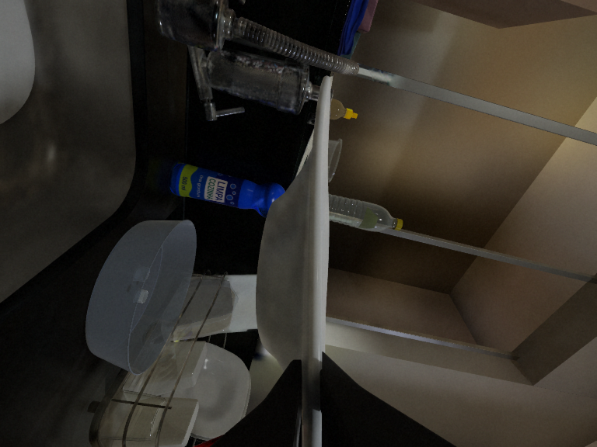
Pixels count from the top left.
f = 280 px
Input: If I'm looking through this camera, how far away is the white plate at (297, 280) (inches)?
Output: approximately 4.5 inches
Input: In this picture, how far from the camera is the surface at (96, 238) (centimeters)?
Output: approximately 37.1 centimeters
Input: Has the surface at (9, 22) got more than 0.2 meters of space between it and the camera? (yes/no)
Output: yes
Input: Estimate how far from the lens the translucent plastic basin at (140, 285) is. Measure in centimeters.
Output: approximately 37.7 centimeters
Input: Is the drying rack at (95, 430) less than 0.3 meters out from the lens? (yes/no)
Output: no
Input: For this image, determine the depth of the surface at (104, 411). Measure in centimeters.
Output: approximately 43.3 centimeters
